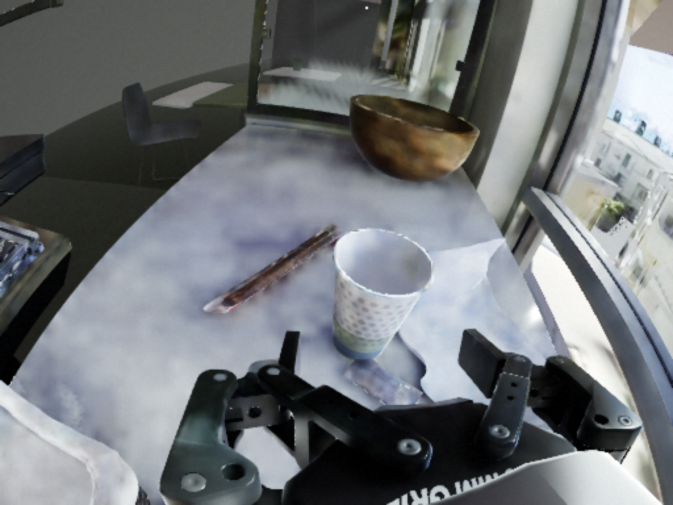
Q1. Which one is closer to the lens, the brown wrapped stick at (275, 267) or the small flat packet at (380, 378), in this image?
A1. small flat packet

Q2. What's the physical length of the paper cup at (373, 312) (cm)? Digits only.
A2. 12.1

Q3. When you look at this picture and think about how far things are from the camera, which would you say is nearer, the chair at (192, 136) or the paper cup at (373, 312)?
A3. paper cup

